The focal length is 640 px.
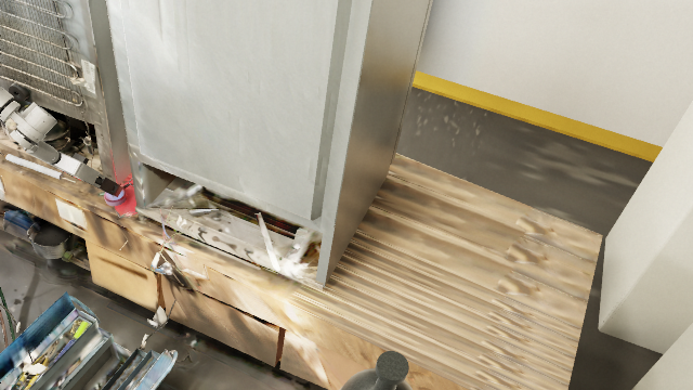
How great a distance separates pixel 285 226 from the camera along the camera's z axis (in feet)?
7.316

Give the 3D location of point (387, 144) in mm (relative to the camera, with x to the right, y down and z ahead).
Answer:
(140, -174, 2224)

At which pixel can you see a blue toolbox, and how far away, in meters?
(88,356), 2.396 meters

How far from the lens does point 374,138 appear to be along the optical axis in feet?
6.402

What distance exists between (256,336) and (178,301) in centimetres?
32.8

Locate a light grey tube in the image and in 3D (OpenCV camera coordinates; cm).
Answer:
(23, 161), at (-115.9, -11.8, 230.9)

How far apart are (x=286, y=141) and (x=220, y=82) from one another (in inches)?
8.83

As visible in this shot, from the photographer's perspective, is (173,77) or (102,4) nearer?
(173,77)

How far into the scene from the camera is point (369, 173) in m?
2.111

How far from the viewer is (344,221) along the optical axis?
200.2 cm

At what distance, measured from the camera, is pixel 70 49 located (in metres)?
1.917

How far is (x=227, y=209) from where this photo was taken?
88.49 inches

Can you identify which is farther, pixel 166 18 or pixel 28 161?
pixel 28 161

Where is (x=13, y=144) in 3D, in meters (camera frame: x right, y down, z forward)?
(-1.219, -0.184, 2.356)

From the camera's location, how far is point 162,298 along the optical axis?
2.479 meters

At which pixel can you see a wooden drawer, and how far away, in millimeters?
(240, 323), 2297 millimeters

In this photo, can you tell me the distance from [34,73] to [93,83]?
20.2 centimetres

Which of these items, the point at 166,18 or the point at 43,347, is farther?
the point at 43,347

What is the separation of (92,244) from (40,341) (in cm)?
38.5

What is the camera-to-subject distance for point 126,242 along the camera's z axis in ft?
7.454
